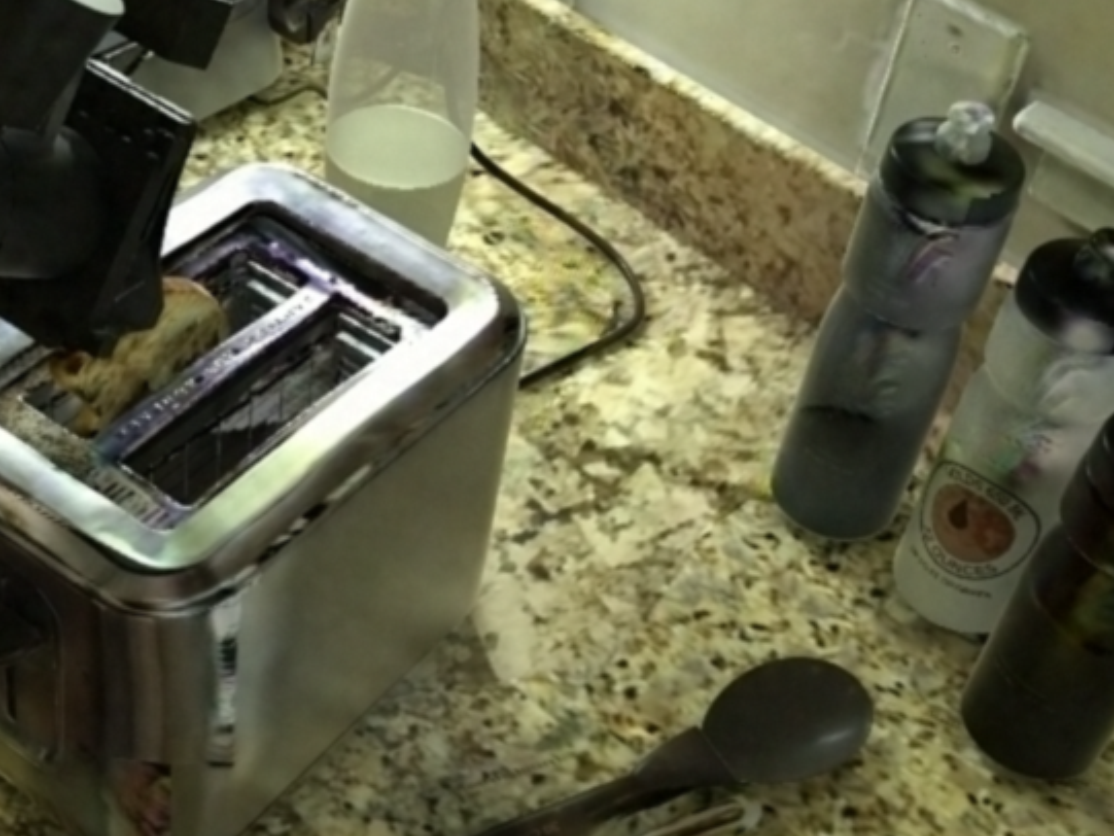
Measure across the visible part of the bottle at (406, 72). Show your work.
Real size ≈ 8.3 cm
Edges: (331, 63), (477, 81)
Size in pixels = √((477 - 331)² + (81 - 63)²) = 147 px
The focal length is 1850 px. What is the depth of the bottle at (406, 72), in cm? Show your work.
Distance from the camera = focal length × real size / size in pixels = 1850 × 8.3 / 147 = 104.5 cm
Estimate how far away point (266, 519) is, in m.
0.72
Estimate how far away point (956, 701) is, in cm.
95.3
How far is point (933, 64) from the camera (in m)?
1.03
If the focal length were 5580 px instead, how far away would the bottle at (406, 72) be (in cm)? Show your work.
Distance from the camera = focal length × real size / size in pixels = 5580 × 8.3 / 147 = 315.1 cm
